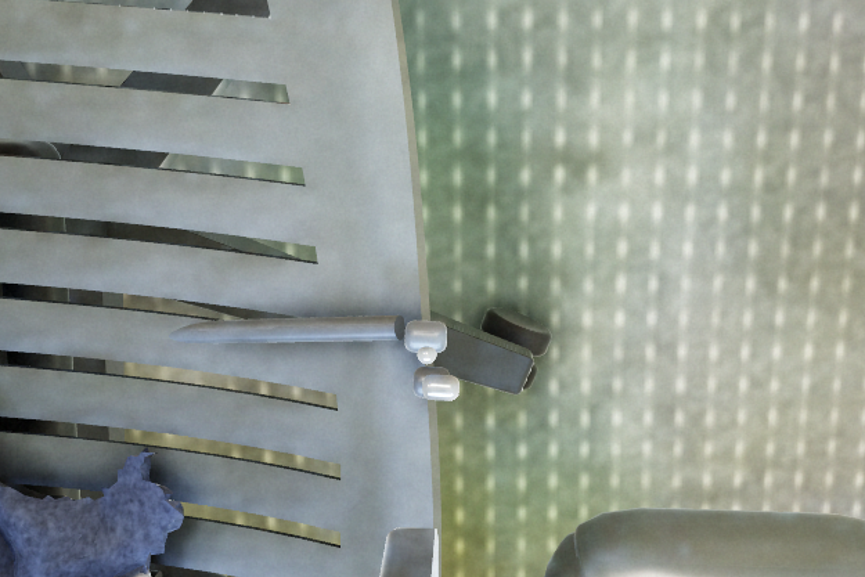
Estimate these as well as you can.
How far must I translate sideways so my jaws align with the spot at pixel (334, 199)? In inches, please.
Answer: Looks like 3.1 inches to the left.
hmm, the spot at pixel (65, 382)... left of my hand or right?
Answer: It's left for the spot at pixel (65, 382).
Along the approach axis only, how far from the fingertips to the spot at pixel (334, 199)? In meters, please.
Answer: Estimated 0.201 meters.
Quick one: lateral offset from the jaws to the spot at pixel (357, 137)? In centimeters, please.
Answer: It comes to 7.1 centimeters to the left.
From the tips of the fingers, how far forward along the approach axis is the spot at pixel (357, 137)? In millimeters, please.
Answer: 195 millimeters in the pointing direction.
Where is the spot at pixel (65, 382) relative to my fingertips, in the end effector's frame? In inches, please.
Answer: Move the gripper 7.2 inches to the left, 1.6 inches down and 9.1 inches forward.
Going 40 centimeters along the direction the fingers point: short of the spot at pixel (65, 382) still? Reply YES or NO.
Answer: NO
